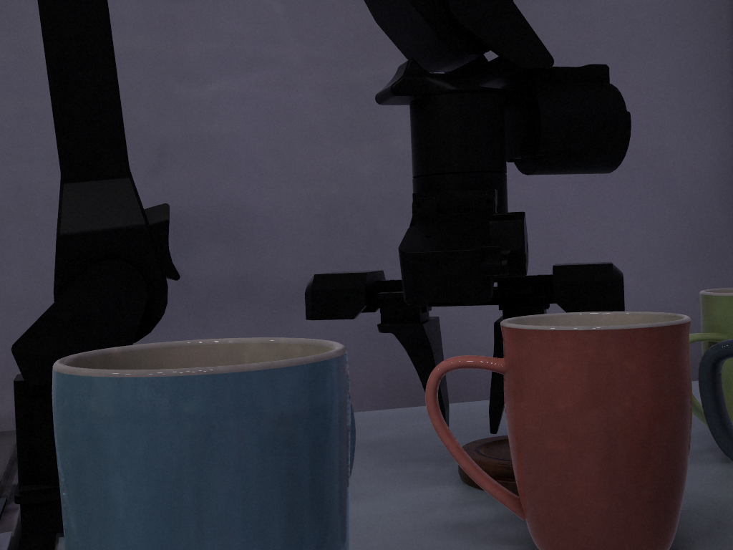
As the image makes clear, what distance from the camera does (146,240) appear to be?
0.482 meters

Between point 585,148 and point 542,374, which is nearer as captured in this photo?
point 542,374

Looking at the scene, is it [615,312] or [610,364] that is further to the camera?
[615,312]

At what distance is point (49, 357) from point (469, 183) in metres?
0.248

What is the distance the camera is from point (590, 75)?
0.580m

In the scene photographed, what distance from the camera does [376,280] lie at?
58.3 centimetres

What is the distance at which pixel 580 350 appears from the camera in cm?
38.2

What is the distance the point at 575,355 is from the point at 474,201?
170 mm

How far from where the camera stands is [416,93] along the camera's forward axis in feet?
1.772

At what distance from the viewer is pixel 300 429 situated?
0.784ft

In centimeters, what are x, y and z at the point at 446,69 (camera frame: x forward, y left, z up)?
(58.3, -5.0, 12.8)

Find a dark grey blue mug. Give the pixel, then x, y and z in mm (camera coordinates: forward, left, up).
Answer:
(717,409), at (337, -127, -48)

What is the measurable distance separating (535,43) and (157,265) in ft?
0.816

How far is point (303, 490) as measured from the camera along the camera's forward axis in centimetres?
24.1

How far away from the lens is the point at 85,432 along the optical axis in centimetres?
23.5

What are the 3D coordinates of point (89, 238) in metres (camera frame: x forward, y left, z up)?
(0.475, 0.141, 0.018)

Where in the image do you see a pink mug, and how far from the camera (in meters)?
(607, 398), 0.380 meters
